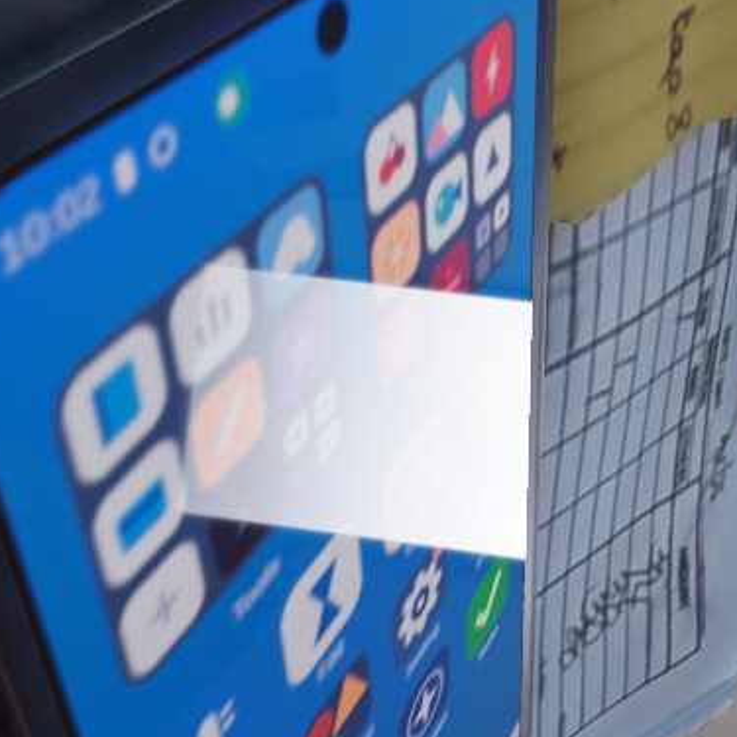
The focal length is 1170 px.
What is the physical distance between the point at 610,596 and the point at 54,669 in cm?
15.4

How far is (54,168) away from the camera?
62 millimetres

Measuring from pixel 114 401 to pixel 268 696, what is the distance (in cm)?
4.1

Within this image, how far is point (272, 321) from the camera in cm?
8.5

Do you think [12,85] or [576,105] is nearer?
[12,85]

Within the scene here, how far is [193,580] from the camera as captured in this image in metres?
0.087

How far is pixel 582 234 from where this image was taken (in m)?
0.156

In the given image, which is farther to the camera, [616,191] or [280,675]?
[616,191]

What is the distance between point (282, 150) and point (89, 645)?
0.034 m

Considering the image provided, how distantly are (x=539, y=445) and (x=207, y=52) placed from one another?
9.2 cm

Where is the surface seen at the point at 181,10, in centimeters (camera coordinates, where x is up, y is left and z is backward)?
(2.1, 1.1, -6.6)

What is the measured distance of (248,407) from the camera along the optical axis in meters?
0.086

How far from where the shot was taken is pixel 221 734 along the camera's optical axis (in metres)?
0.098

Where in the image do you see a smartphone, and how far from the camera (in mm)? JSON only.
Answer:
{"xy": [83, 217], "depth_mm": 65}

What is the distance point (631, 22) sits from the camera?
0.141 m

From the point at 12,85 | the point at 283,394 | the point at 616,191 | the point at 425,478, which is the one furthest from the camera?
the point at 616,191

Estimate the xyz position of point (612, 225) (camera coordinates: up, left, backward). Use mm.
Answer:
(20, -34, -160)

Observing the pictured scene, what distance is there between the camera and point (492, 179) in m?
0.113
